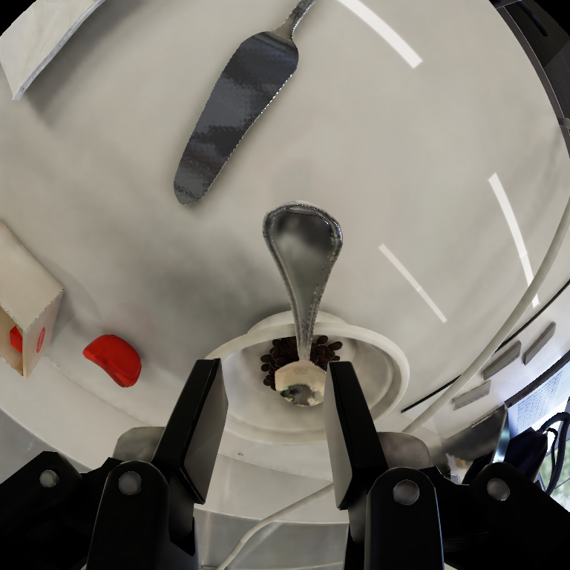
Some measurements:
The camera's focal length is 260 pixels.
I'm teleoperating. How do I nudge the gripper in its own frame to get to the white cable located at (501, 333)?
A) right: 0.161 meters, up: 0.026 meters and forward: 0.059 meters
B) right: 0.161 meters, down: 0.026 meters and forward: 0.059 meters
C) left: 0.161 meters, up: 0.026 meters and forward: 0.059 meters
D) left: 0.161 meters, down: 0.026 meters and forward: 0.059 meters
B
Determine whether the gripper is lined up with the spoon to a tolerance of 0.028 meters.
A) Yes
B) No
B
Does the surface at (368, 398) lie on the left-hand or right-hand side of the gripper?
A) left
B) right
B
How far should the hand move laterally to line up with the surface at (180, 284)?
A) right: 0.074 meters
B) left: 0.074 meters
B
